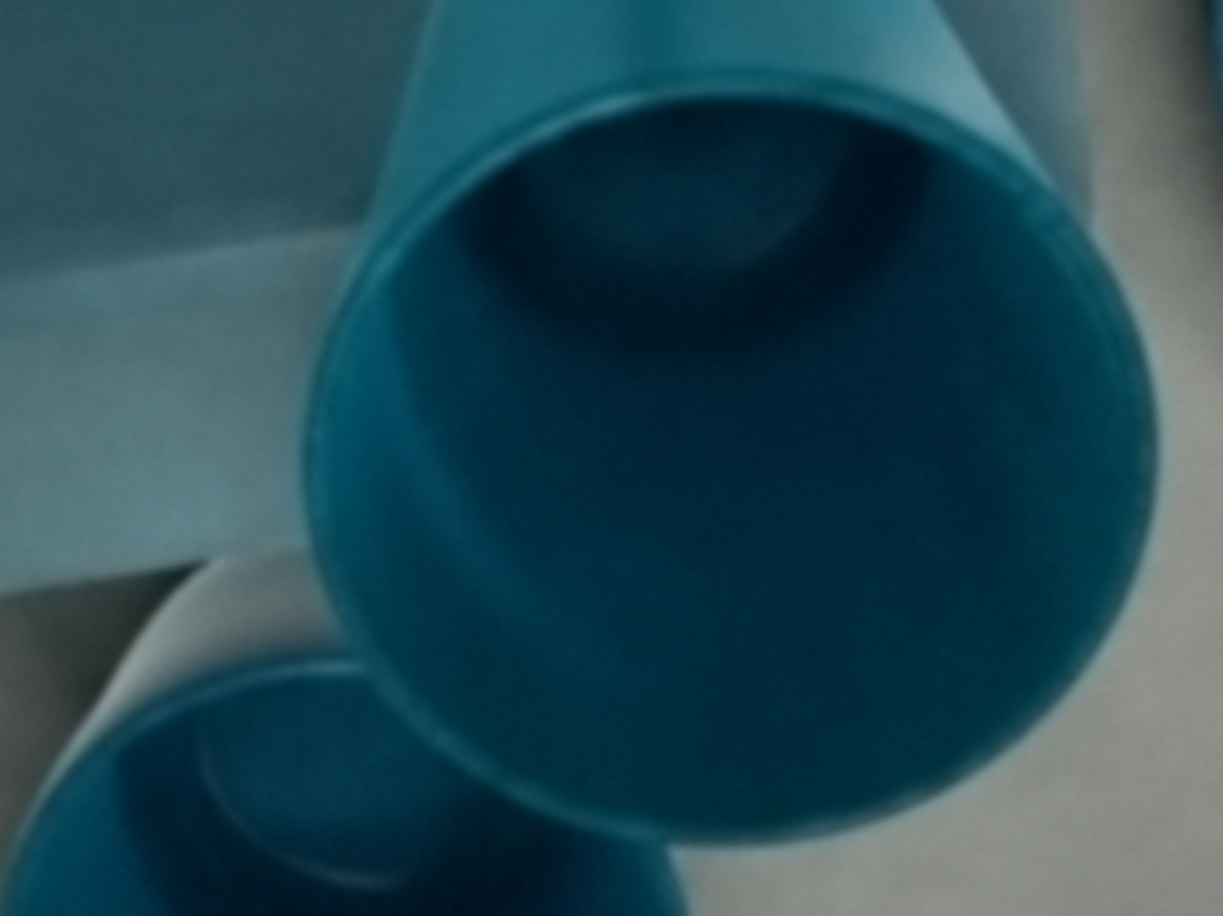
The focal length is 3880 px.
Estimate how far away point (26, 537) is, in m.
0.25
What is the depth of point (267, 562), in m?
0.33
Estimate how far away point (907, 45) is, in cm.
19.3
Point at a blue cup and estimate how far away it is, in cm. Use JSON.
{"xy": [663, 280], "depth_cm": 24.0}
